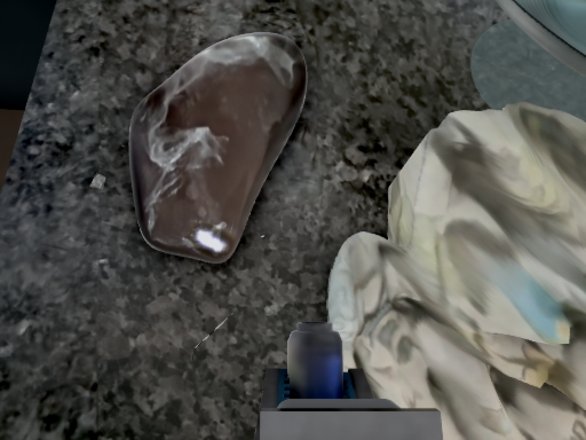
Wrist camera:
Is point x=224, y=227 more distant from the camera than 400 mm?
no
Compute the depth of point x=293, y=123 in camera coordinates.
344 mm
What's the depth to point x=260, y=135?
321 mm
I'd like the distance from the camera to point x=212, y=141.
317 mm
Guess how far point x=511, y=427 is from the lens.
248 mm
From point x=260, y=135, how far is point x=212, y=141?
42 mm
